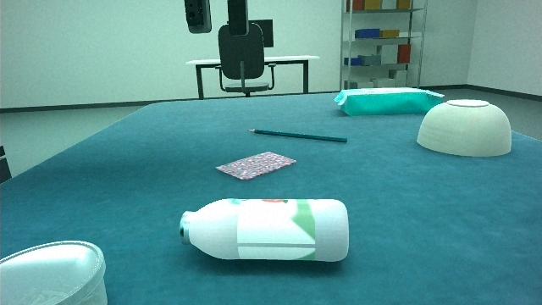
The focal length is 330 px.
Q: In this picture, how far from the camera is pixel (380,152)? Report lengths in centimetres. A rough figure will do. Say it as you would aloud.
A: Forty-three centimetres
Q: In this picture, how far from the camera is the pink patterned rectangle @ (235,167)? Report lengths in centimetres. A rough figure will do. Say it as you would aloud.
A: Thirty-nine centimetres
Q: In this picture, how far from the camera is the pencil @ (343,140)? Report lengths in centimetres. A rough figure will do. Say it as you would aloud.
A: Forty-eight centimetres
Q: In this picture, how far from the camera is pixel (351,270)? Report lengths in centimetres. A rough figure will do. Say it as you would aloud.
A: Twenty-one centimetres
Q: In this picture, how far from the camera is pixel (407,99)? Report lengths in centimetres. A rough figure will do. Say it as you would aloud.
A: Sixty-four centimetres
Q: In this picture, how far from the camera is pixel (179,124)? Report lengths in centimetres. A rough figure will do. Say it as you would aloud.
A: Sixty-four centimetres
